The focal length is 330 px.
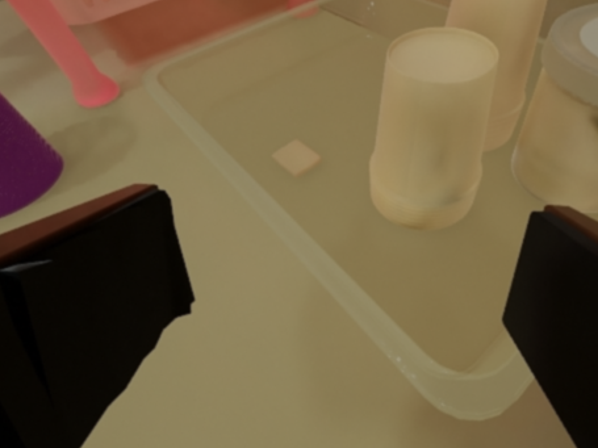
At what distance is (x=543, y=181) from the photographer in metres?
0.181

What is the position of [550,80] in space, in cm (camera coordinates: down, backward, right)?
(-7.6, -15.2, 13.4)

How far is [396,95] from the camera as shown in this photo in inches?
5.92

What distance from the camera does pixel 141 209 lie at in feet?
0.193

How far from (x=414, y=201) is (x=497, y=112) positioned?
95 millimetres

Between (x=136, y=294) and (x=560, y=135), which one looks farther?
(x=560, y=135)

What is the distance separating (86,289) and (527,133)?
226mm

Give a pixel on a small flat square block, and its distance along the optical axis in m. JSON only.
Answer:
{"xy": [293, 151], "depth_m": 0.261}

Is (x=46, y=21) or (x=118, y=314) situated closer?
(x=118, y=314)

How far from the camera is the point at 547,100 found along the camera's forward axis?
0.513 feet

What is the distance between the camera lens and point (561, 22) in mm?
151

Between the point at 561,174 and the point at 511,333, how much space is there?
0.165m

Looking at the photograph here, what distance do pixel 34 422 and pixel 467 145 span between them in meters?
0.173

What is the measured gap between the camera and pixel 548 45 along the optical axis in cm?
14.8

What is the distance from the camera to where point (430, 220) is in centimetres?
19.1

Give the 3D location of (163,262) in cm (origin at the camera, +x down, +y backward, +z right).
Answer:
(0.7, -6.6, -2.3)

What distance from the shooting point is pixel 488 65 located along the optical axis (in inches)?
5.42

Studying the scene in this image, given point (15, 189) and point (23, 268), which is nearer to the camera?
point (23, 268)
